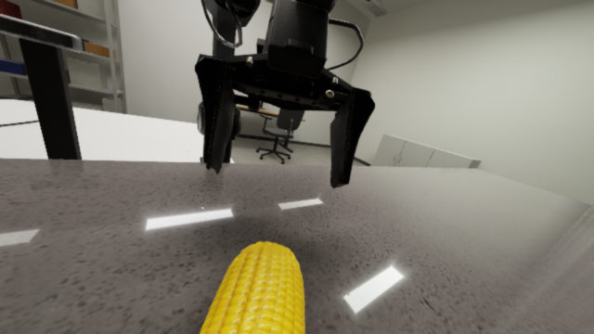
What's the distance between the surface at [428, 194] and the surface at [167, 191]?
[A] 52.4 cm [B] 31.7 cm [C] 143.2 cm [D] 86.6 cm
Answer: A
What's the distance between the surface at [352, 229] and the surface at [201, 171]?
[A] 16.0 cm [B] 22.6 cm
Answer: B
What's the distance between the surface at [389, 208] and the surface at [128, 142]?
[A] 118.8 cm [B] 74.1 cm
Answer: B
